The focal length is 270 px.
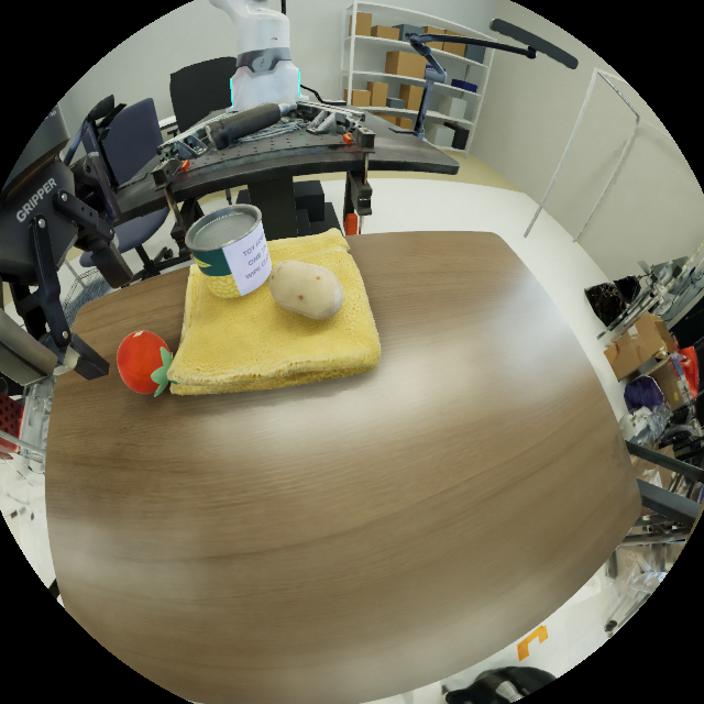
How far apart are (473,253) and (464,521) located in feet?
0.986

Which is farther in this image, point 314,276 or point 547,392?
point 547,392

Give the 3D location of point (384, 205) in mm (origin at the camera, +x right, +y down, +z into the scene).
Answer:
(226, -1025, 1653)

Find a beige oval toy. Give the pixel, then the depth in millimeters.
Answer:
[307, 287], 168 millimeters

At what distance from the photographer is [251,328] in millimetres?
200

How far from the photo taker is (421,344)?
0.735ft

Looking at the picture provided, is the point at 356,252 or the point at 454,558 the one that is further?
the point at 356,252

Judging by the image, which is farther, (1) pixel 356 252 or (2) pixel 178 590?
(1) pixel 356 252

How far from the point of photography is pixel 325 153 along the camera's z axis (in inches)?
12.03

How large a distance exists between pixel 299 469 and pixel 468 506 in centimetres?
12.3

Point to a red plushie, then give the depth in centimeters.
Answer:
[150,353], 15.8 centimeters

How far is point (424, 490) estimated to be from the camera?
0.163 meters

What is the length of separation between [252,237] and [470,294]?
0.220 meters

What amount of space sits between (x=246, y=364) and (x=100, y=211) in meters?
0.168

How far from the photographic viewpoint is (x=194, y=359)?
166mm

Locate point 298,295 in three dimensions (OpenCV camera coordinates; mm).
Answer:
(-35, -37, 170)

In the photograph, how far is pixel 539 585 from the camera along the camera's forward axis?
0.115 m

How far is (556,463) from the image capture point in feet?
0.558

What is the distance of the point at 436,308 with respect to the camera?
247 millimetres
